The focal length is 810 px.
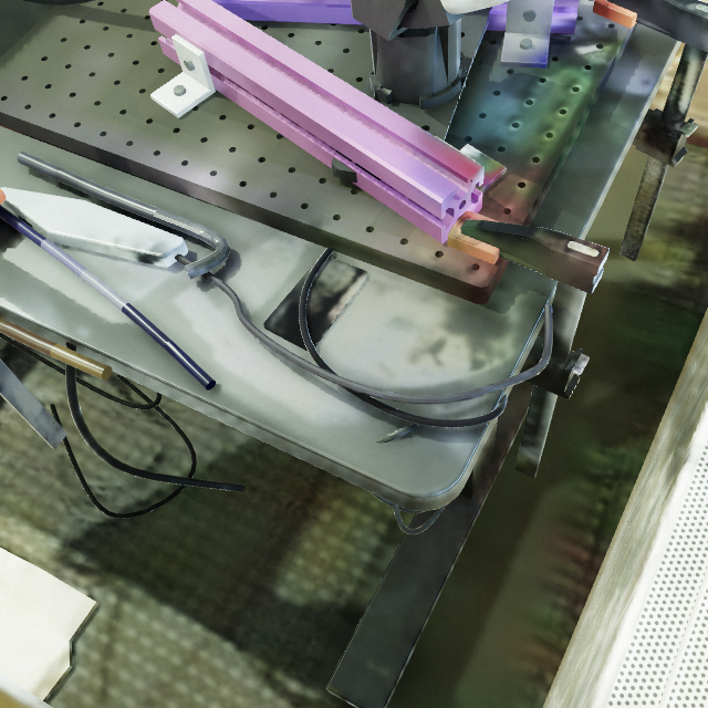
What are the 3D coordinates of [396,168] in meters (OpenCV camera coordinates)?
(0.027, -0.116, 0.511)

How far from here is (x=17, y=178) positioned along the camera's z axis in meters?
0.63

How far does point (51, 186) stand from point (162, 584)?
2.493ft

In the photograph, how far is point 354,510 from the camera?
48.93 inches

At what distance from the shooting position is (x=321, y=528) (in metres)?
1.23

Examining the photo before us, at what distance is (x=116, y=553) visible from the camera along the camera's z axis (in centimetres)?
124.3

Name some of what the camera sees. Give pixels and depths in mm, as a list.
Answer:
- black cord (451,425): 469 mm

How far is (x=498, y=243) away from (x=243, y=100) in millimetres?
227

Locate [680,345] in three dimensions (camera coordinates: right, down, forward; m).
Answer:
(0.537, -0.014, 1.335)

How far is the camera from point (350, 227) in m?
0.55

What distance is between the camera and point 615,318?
4.508 ft

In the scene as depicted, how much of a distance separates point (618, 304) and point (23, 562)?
104.6 cm

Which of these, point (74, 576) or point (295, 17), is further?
point (74, 576)

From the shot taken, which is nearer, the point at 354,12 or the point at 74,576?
the point at 354,12

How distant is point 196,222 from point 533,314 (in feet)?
0.79

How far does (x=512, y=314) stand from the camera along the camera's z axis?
0.52 metres

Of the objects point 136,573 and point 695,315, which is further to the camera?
point 695,315

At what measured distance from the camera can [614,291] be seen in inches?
55.18
